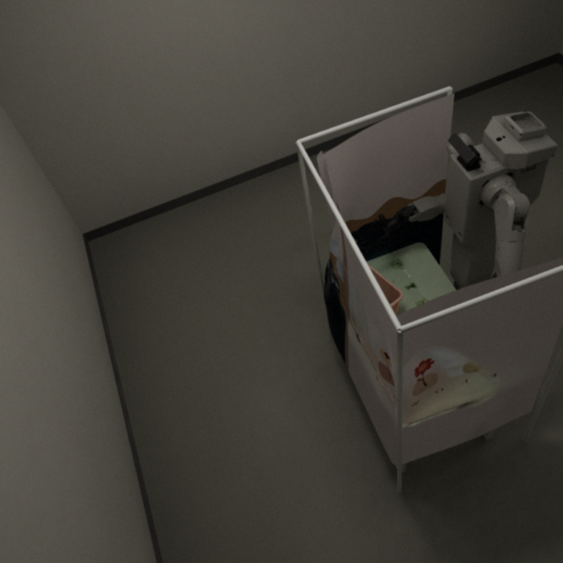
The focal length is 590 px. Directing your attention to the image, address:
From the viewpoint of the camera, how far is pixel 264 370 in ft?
12.932

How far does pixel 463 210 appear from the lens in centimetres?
268.7

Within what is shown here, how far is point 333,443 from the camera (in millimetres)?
3565

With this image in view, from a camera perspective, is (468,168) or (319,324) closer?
(468,168)

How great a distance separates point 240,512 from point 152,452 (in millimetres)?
701

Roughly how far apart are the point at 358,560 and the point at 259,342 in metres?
1.518

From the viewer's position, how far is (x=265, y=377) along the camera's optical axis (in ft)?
12.817

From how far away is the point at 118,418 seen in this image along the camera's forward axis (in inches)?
143.52

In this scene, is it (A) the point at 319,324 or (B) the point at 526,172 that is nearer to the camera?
(B) the point at 526,172

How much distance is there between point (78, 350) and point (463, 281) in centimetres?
217.1

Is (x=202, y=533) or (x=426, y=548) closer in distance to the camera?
(x=426, y=548)

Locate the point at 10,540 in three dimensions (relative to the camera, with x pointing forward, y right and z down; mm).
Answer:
(1791, -819, 784)

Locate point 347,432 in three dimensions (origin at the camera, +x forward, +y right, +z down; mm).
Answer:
(3594, 398, 914)

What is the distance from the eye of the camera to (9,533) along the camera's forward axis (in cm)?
179.9

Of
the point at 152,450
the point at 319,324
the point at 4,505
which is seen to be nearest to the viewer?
the point at 4,505

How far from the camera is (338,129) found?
2.696 m

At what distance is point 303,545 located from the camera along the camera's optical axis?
3.243 m

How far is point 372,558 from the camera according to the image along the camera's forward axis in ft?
10.333

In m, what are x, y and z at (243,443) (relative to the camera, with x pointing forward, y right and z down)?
(3.655, -0.233, 0.998)

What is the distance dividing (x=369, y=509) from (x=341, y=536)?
8.51 inches

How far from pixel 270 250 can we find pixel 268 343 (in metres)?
0.839

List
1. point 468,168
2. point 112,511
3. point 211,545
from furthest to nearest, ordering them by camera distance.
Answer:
point 211,545 → point 112,511 → point 468,168

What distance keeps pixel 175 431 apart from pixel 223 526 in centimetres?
68.9
